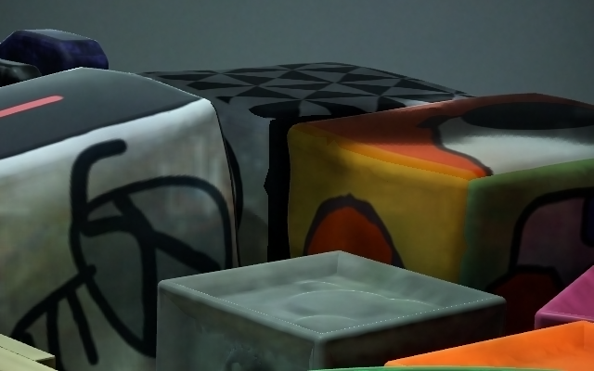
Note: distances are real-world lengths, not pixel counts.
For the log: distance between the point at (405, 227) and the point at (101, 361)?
3.0 inches.
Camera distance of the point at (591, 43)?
58.6 inches.
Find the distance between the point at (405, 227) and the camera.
15.9 inches.
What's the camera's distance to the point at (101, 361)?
15.3 inches.
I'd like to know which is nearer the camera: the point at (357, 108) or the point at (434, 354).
The point at (434, 354).
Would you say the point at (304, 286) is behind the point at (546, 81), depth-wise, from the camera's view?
Nope.
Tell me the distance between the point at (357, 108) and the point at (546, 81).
42.5 inches.
